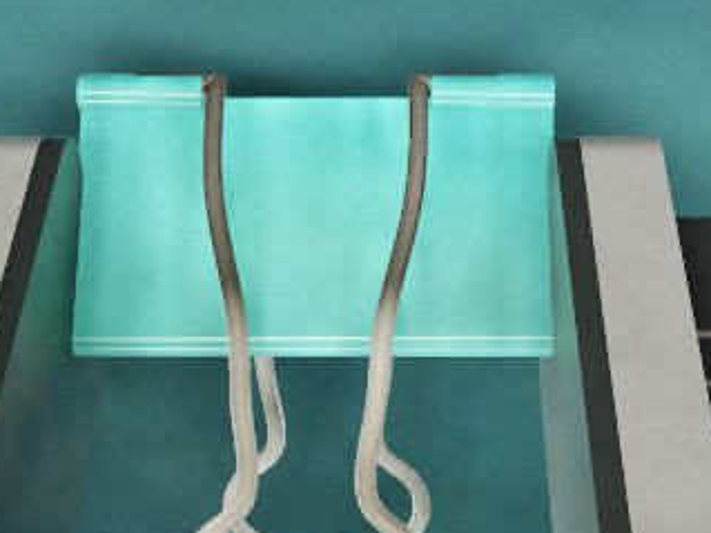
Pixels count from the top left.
Q: Can you tell me whether point column 540, row 52 or the teal binder clip at column 413, row 204 is closer to the camera?
A: The teal binder clip at column 413, row 204, it seems.
Q: Work out which of point column 114, row 360 and point column 99, row 88 is closer to the camera.
A: I'd say point column 99, row 88.
Q: what is distance of point column 495, row 36 to the camera
A: 14.3 cm from the camera.
